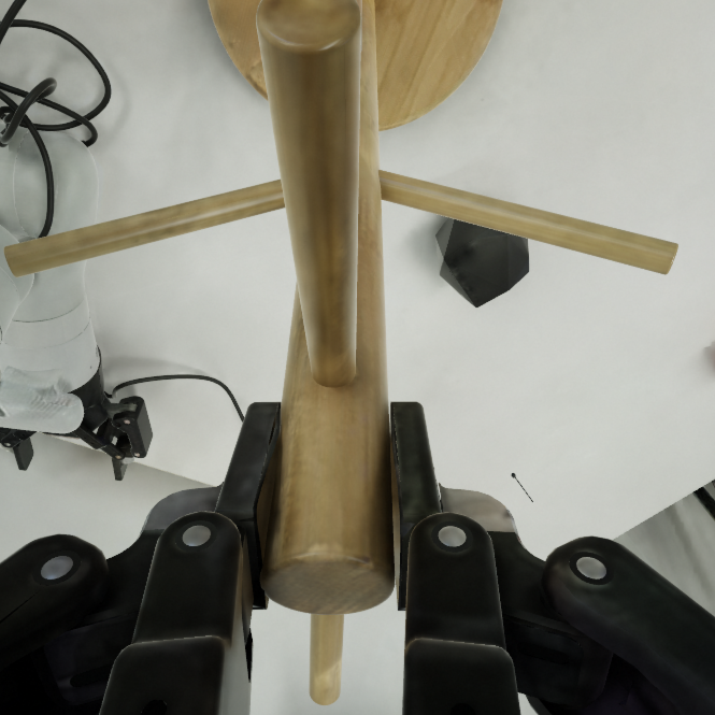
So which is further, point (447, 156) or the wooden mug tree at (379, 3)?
Point (447, 156), by depth.
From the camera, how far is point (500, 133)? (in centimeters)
Estimated at 43.0 cm.
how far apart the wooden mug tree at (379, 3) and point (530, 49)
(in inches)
I get 4.3 in.
